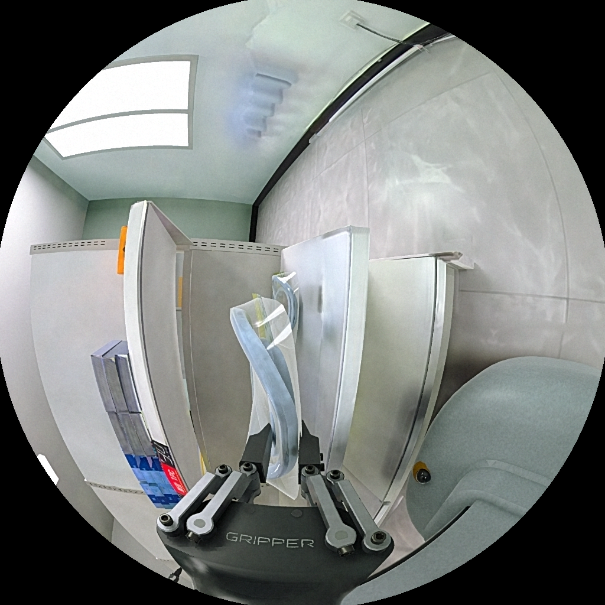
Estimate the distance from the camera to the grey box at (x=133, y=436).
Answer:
about 7.3 inches
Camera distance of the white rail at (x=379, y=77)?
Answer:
about 24.4 inches
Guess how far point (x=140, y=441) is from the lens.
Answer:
about 7.5 inches
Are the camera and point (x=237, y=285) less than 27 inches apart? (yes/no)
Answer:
yes
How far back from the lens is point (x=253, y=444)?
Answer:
about 4.2 inches
